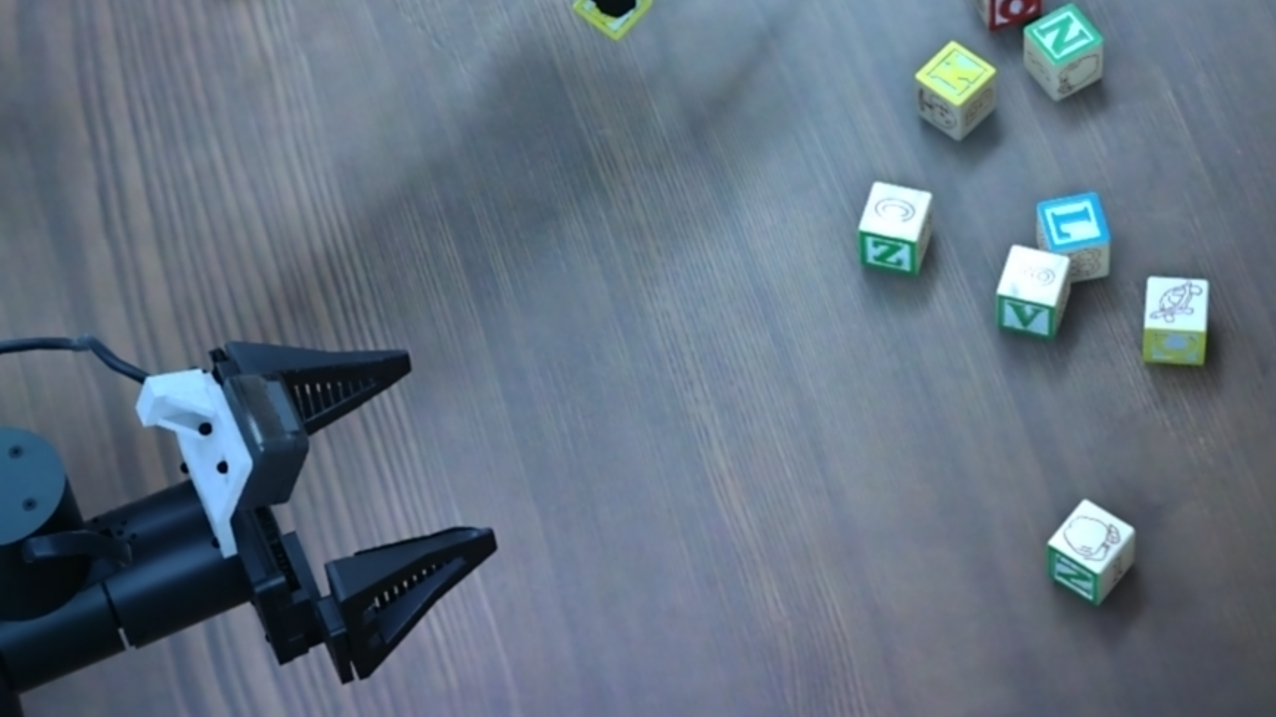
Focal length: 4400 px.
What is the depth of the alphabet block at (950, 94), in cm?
233.6
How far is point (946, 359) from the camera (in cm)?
213.9
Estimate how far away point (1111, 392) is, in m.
2.12
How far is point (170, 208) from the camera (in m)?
2.21
